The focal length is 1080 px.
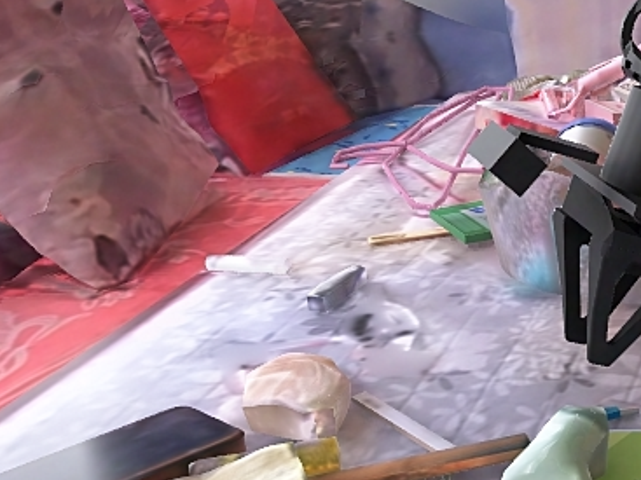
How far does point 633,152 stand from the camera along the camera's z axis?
570 mm

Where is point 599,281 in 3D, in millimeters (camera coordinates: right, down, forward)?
(151, 23, 574)

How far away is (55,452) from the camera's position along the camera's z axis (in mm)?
691

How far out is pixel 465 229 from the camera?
3.273ft

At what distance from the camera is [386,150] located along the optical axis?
131.7 cm

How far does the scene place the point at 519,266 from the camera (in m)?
0.882

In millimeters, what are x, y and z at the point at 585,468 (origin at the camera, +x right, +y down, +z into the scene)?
(143, 124, 572)

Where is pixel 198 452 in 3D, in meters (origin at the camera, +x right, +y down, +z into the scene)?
(-0.073, 0.128, 0.660)

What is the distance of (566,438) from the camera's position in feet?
1.893

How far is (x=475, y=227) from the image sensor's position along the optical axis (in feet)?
3.282

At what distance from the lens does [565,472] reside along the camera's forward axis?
0.562 meters

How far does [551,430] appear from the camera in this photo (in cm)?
59.1
